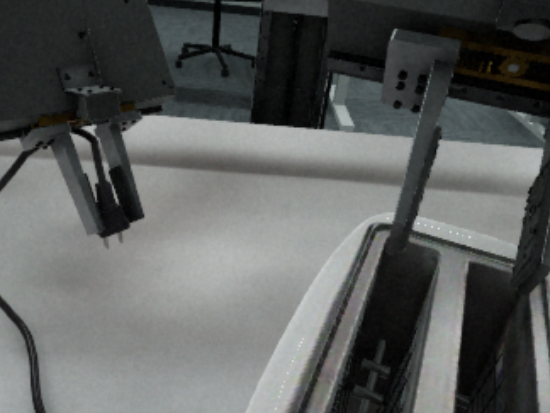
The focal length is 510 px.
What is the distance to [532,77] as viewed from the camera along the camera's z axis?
8.22 inches

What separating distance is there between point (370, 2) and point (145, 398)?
0.958ft

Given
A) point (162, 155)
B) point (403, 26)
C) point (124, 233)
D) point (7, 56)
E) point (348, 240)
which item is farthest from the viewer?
point (162, 155)

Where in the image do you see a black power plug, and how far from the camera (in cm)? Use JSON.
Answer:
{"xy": [106, 198], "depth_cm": 38.5}

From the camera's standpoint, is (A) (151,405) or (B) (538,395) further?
(A) (151,405)

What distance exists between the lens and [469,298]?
273 millimetres

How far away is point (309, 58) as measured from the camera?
40.04 inches

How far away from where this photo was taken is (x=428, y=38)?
0.670ft

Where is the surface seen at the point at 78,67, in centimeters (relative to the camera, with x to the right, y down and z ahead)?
(-14.3, -10.1, 37.3)

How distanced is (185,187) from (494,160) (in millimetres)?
478

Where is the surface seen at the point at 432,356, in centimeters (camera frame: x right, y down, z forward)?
(6.2, 5.9, 20.2)

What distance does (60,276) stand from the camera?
17.87 inches

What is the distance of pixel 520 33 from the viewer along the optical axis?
0.183 meters

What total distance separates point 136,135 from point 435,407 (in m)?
0.624

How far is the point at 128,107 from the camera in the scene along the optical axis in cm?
39.9

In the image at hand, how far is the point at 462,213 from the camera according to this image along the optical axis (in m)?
0.642

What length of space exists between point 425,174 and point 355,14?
0.081m
